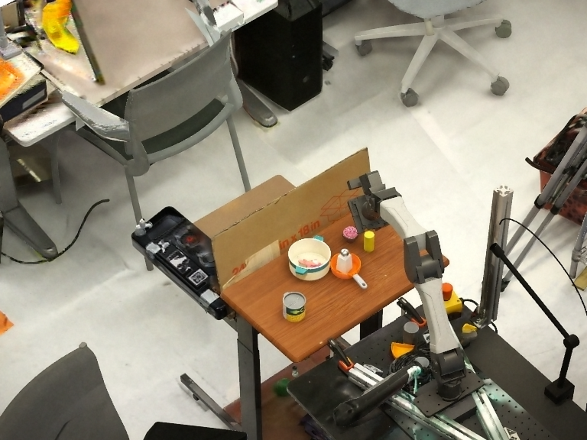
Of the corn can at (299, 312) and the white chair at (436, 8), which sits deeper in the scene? Seen from the camera, of the corn can at (299, 312) and the white chair at (436, 8) the further one is the white chair.
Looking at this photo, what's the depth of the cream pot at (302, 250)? From the lens, the cream pot at (302, 250) is about 4.57 meters away.
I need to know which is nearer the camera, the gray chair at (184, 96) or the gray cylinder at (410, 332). From the camera's viewpoint, the closer of the gray chair at (184, 96) and the gray cylinder at (410, 332) is the gray cylinder.
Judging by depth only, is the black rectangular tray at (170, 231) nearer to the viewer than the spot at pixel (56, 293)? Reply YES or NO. YES
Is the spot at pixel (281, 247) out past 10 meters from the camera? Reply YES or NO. NO
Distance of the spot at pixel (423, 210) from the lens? The depth of the spot at pixel (423, 210) is 5.79 meters.
